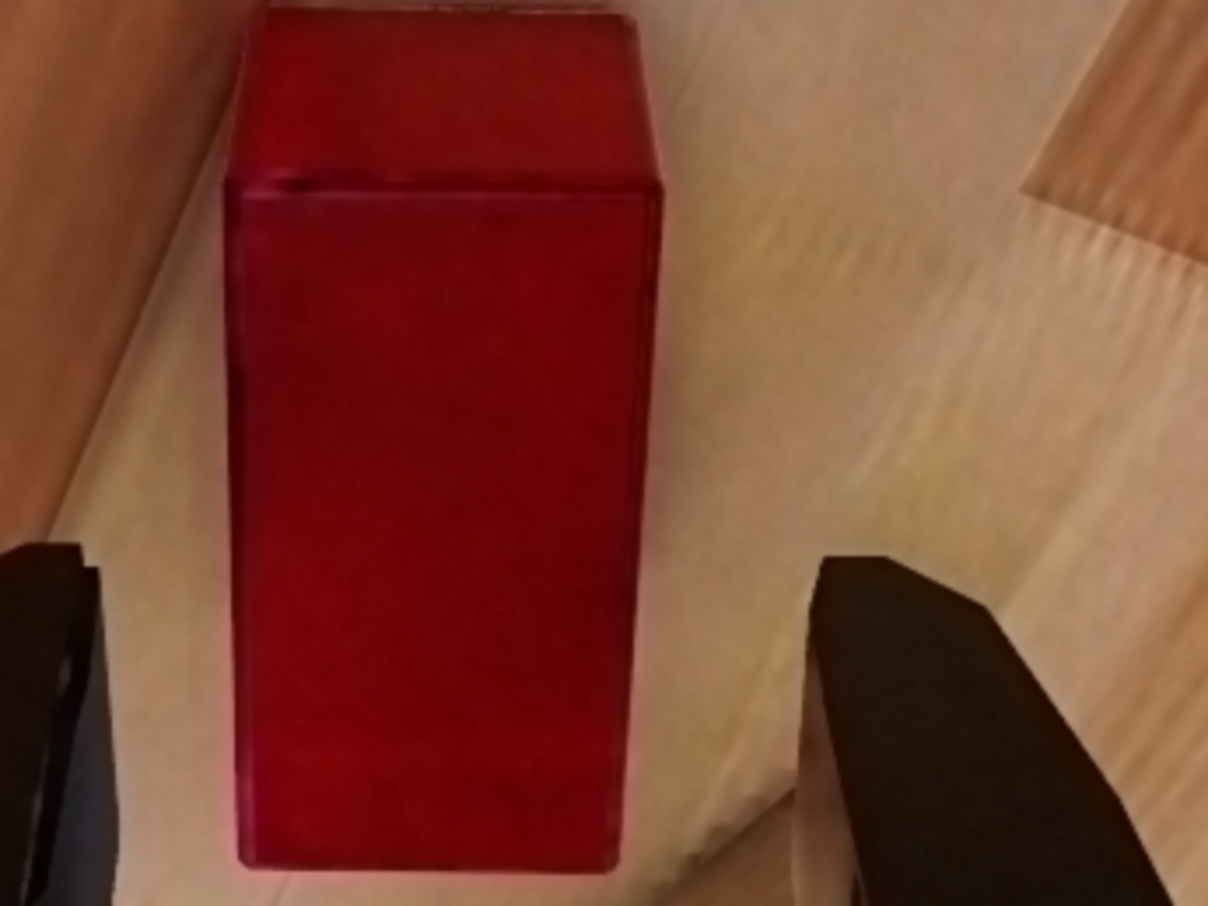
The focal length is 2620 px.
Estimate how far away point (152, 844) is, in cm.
24.0
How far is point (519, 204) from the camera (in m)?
0.17
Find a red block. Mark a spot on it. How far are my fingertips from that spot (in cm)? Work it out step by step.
Where the fingertips would meet: pixel (454, 671), depth ≈ 17.6 cm
Red block: pixel (495, 176), depth ≈ 17.4 cm
Forward = object depth - fingertip depth = 17.4 - 17.6 = -0.2 cm
Right of the fingertips ≈ 0.3 cm
Down from the fingertips ≈ -3.3 cm
Straight-line distance = sqrt(forward^2 + right^2 + down^2) = sqrt((-0.2)^2 + 0.3^2 + (-3.3)^2) = 3.3 cm
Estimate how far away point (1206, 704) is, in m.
0.23
